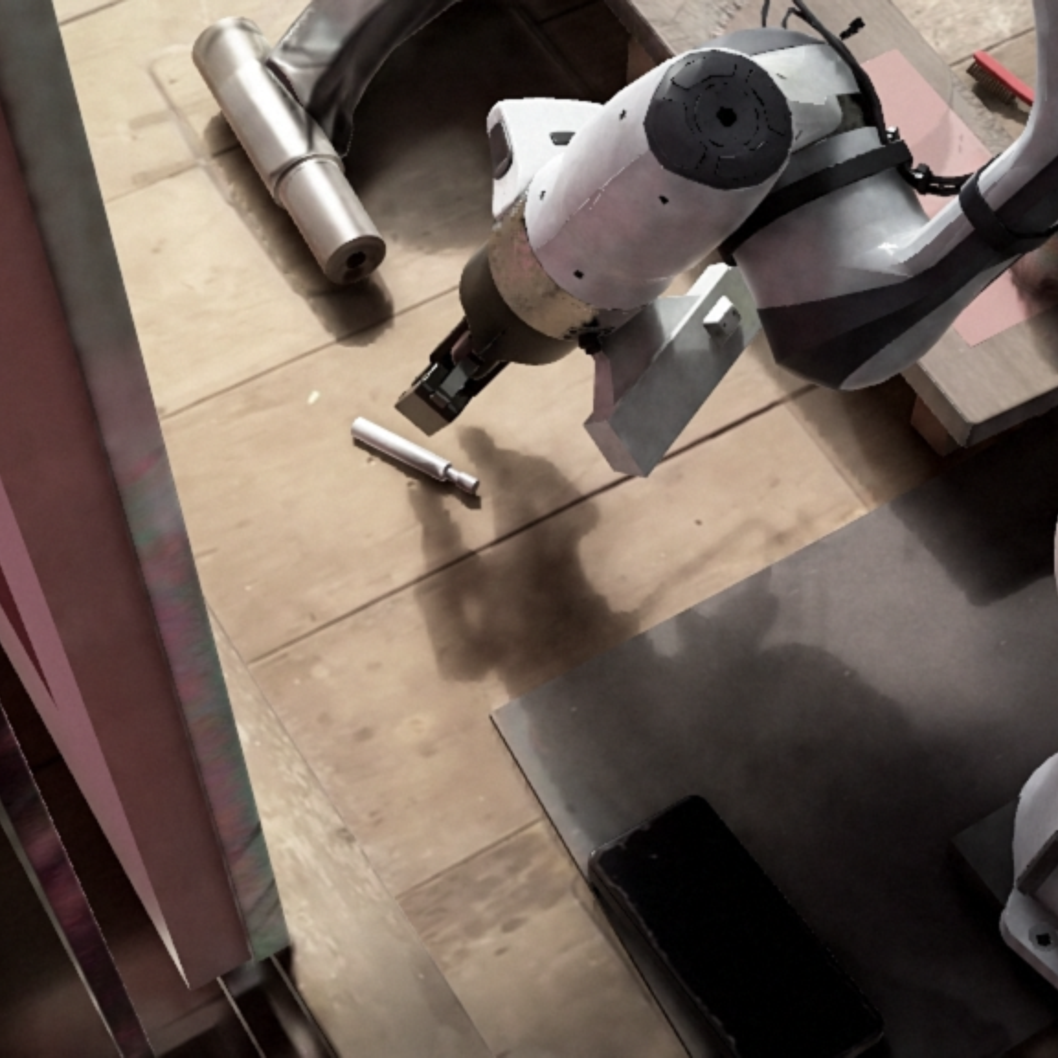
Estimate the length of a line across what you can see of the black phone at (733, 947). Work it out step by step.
True size ≈ 7.7 cm
Edges: (677, 993), (789, 902)
Apparent size = √((789 − 677)² + (993 − 902)²) = 144 px
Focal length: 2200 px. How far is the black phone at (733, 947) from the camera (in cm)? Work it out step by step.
Distance = focal length × true size / apparent size = 2200 × 7.7 / 144 = 117.6 cm
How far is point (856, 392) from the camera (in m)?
1.359
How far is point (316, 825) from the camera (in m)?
1.135
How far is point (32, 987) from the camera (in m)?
1.114
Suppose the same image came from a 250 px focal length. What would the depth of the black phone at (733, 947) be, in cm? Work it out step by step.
Distance = focal length × true size / apparent size = 250 × 7.7 / 144 = 13.4 cm
